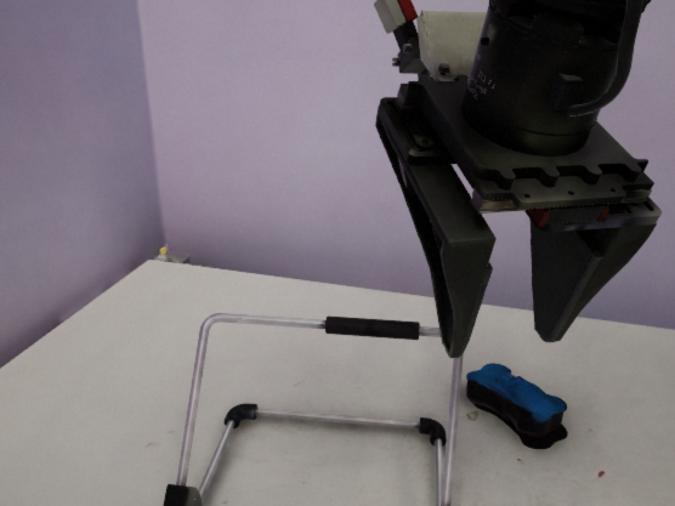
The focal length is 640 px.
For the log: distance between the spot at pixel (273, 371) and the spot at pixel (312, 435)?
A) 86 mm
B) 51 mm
A)

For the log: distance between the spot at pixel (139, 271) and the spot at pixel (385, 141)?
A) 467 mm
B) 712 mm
A)

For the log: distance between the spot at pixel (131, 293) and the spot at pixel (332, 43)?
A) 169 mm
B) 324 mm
B)

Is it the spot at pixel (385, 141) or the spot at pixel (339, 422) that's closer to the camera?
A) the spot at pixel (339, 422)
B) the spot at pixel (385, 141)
B)

